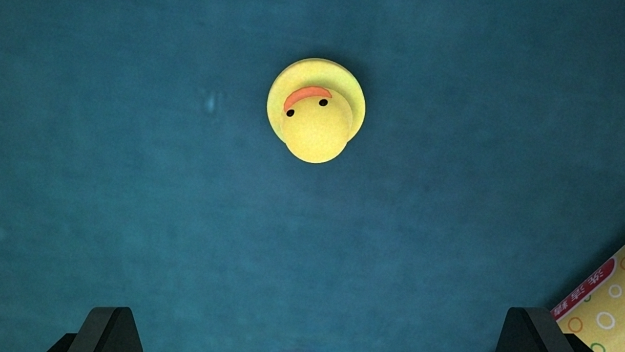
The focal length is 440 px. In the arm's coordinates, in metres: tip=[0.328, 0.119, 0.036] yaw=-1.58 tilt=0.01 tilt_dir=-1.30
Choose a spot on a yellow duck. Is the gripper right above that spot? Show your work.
Yellow duck: at (304, 111)
Going straight down, the gripper lands at: (314, 143)
Offset right in the image ≈ -0.005 m
Offset up in the image ≈ 0.012 m
Image right, in the arm's axes = (cos(yaw), sin(yaw)) = (cos(-1.58), sin(-1.58)) = (-0.009, -1.000)
Image up, in the arm's axes = (-sin(yaw), cos(yaw)) = (1.000, -0.009)
Move = offset right · image right + offset up · image up = -0.005 · (-0.009, -1.000) + 0.012 · (1.000, -0.009) = (0.012, 0.005) m
New position = tip + move = (0.328, 0.119) + (0.012, 0.005) = (0.340, 0.124) m
Length of the move = √(0.012² + 0.005²) = 0.013 m
Lined up (within 0.02 m)? 0.013 < 0.02, so yes
